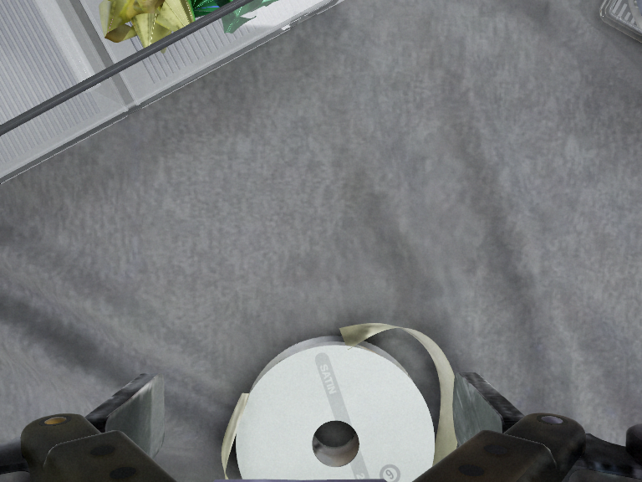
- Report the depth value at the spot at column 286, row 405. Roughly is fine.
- roughly 8 inches
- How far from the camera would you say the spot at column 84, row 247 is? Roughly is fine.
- roughly 9 inches
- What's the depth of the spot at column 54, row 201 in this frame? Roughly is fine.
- roughly 9 inches
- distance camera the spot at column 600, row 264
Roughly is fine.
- roughly 9 inches
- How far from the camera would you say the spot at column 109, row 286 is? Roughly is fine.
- roughly 9 inches
